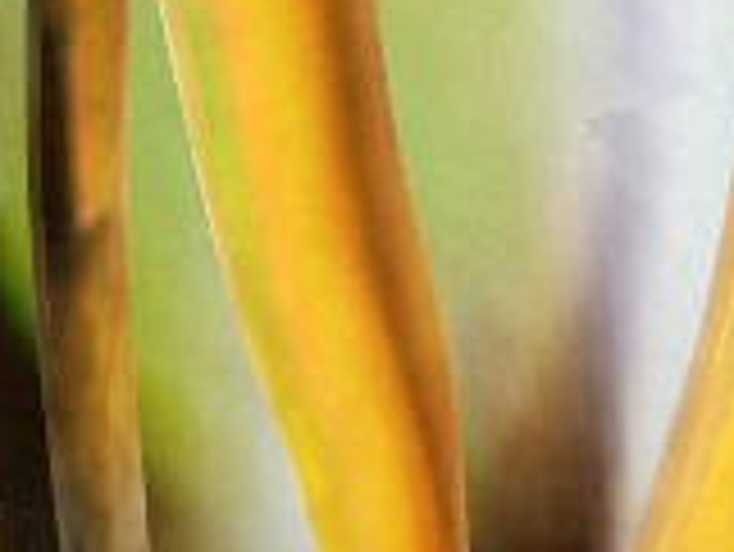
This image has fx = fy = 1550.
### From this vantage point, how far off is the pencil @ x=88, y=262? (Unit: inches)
around 4.8 inches

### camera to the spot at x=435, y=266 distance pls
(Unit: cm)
around 12.9 centimeters

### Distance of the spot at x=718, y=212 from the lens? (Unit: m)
around 0.126 meters

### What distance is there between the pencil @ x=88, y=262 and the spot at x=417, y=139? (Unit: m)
around 0.028 meters

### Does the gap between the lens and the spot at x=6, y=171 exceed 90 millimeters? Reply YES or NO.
YES

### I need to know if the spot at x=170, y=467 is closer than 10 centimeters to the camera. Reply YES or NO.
NO

